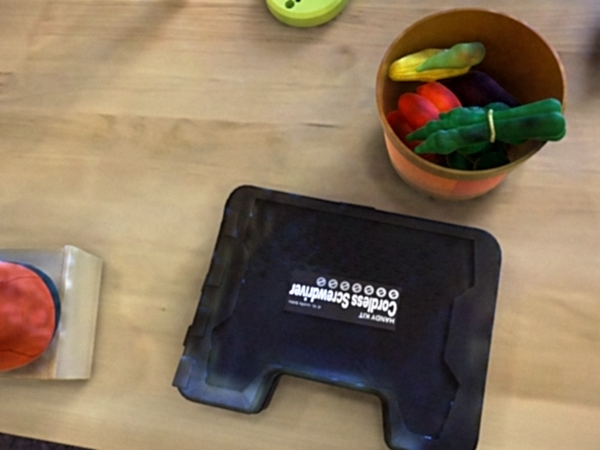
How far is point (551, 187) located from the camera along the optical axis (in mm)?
462

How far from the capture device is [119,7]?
1.906ft

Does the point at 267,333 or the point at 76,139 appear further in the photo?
the point at 76,139

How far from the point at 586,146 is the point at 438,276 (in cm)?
19.8

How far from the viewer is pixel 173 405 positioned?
1.512ft

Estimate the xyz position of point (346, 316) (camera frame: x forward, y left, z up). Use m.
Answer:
(0.398, -0.035, -0.070)

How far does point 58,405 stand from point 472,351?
36.3 cm

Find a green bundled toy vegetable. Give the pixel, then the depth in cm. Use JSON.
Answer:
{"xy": [490, 127], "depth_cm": 36.4}

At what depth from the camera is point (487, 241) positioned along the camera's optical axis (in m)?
0.395

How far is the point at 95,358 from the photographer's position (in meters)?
0.482

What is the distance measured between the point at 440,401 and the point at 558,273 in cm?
16.1

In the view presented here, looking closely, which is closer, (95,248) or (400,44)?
(400,44)

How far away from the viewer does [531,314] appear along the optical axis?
437 millimetres

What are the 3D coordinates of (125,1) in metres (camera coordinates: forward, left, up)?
(0.582, 0.193, 0.248)

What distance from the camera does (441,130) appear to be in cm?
38.2

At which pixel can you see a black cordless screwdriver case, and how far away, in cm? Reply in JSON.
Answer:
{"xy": [344, 282], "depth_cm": 40.5}

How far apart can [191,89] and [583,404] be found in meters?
0.455

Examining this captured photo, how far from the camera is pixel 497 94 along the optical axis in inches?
17.29

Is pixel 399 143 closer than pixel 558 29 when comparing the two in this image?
Yes
